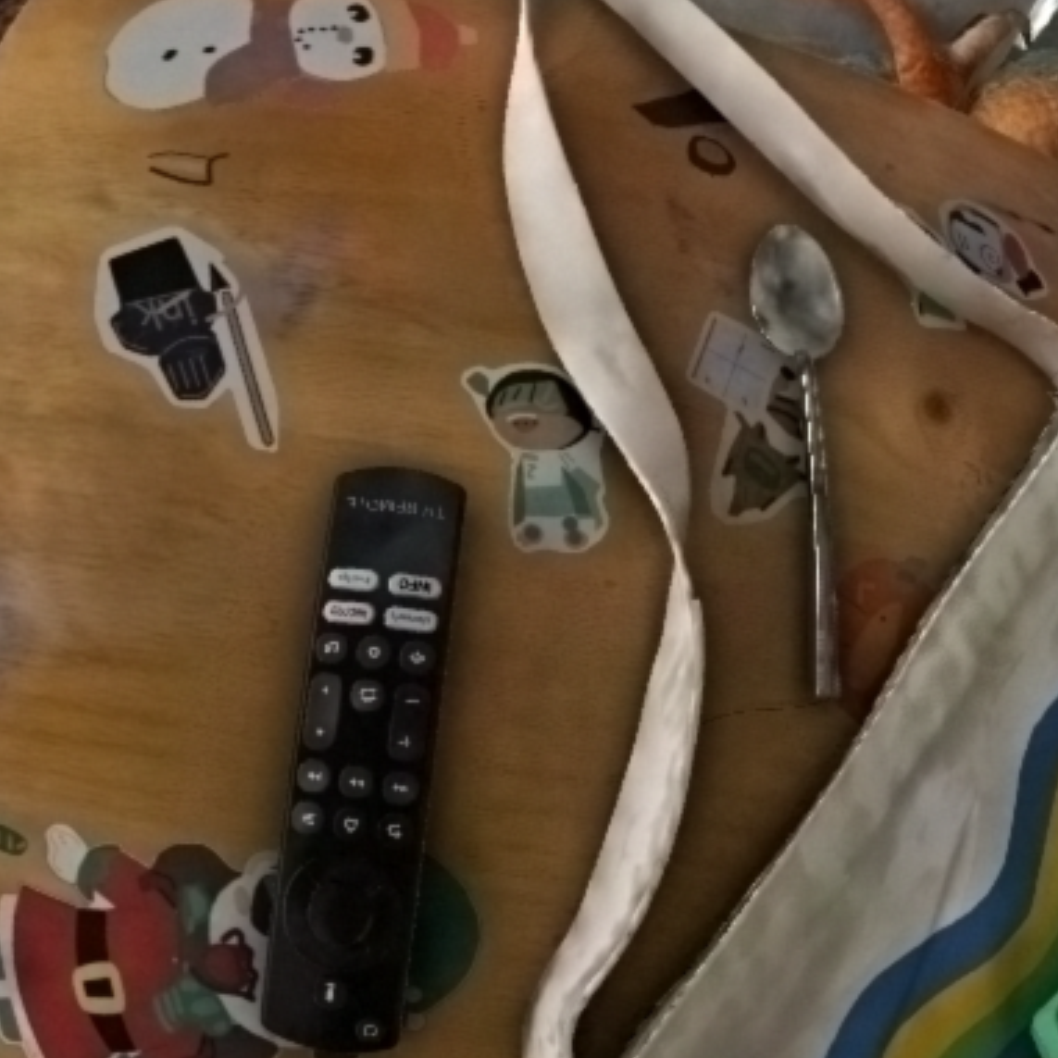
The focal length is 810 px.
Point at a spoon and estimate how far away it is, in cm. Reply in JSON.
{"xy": [781, 284], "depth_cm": 25.2}
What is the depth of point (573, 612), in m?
0.226
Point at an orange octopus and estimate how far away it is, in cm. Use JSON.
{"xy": [1045, 87], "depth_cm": 63.3}
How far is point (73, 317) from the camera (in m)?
0.233
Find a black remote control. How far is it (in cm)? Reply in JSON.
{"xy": [337, 976], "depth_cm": 18.7}
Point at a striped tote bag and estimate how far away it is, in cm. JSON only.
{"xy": [1012, 831], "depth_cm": 21.8}
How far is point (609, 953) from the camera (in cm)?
18.5
